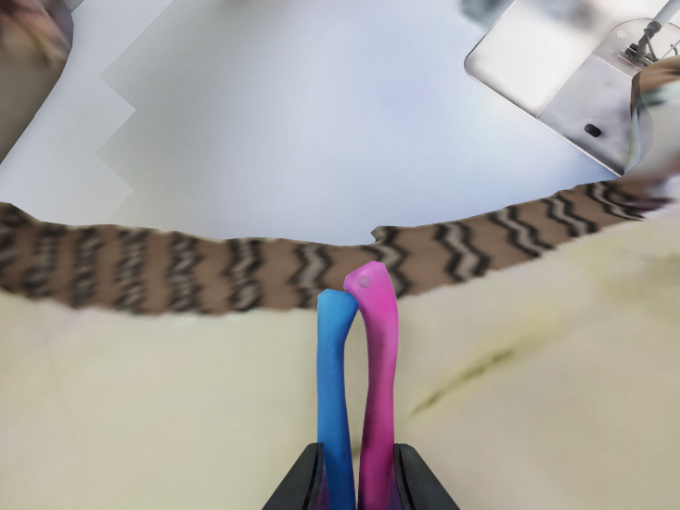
> Which one is the hand closer to, the pink blue thread snips at (379, 319) or the spot at pixel (657, 351)?
pink blue thread snips at (379, 319)
> In the wrist camera image, what side-to-side and up-down translation aligns the tool tip with the spot at pixel (417, 280)? I need it in meters. Just the number. Count right and down as positive.
(0.021, -0.023)
> how far forward along the gripper's pointing direction is the spot at pixel (417, 280) relative to the finger tips
I need it in meters. Just the number.
0.056
